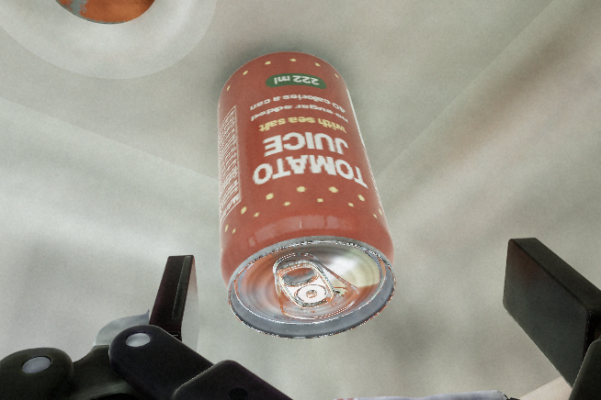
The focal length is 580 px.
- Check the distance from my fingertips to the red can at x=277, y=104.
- It measures 6.5 centimeters.
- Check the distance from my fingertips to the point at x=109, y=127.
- It measures 13.7 centimeters.
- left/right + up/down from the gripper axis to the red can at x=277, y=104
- It's 1.6 centimeters left and 3.6 centimeters up.
